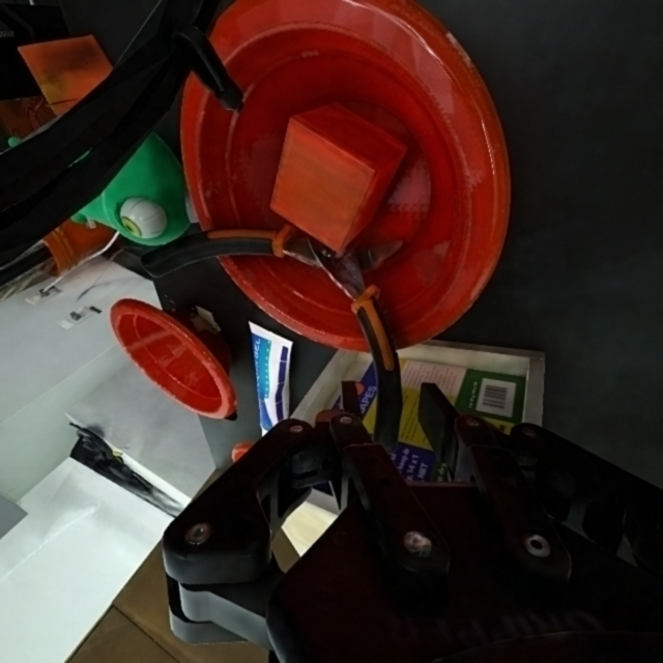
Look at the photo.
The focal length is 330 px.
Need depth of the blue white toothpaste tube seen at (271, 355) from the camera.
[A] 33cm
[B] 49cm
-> A
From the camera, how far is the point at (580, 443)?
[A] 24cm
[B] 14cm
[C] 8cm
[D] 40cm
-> A
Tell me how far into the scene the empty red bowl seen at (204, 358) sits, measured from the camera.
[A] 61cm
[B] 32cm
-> B
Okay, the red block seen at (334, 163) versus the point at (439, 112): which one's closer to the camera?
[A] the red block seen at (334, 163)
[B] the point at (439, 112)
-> B
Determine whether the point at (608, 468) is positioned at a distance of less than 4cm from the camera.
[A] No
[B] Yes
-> A
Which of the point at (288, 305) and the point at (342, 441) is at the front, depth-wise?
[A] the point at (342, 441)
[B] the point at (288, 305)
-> A
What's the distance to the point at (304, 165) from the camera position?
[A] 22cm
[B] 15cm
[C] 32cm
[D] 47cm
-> B
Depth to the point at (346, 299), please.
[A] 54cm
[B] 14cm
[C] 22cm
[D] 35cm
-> C
